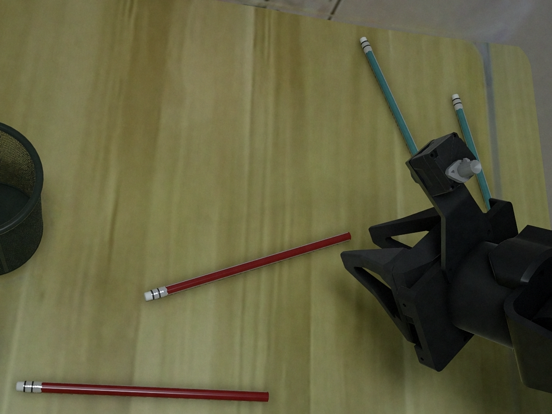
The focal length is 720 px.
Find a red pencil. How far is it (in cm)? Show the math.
Location: (95, 387)
Edge pixels: (16, 386), (269, 396)
Span in pixels = √((269 − 16)² + (396 − 386)²) = 253 px
True span ≈ 18.3 cm
Distance = focal length × true span ÷ span in pixels = 720 × 18.3 ÷ 253 = 52.1 cm
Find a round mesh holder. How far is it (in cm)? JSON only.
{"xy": [29, 229], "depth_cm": 50.4}
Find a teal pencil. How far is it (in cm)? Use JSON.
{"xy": [403, 128], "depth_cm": 68.2}
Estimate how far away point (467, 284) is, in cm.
42.1
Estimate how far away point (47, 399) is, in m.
0.516
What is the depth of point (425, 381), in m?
0.593
